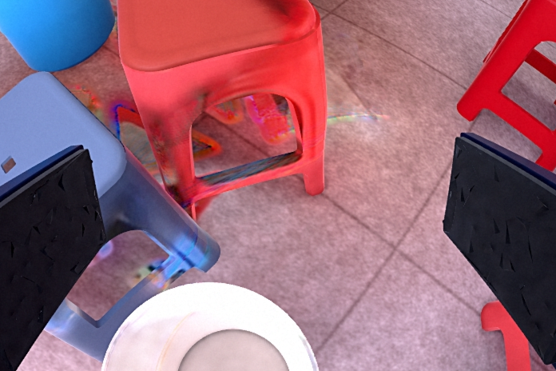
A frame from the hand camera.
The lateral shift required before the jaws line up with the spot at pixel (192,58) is 9.9 centimetres to the left.
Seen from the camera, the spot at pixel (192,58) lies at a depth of 47.8 centimetres.
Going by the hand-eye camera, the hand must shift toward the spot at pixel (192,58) up.
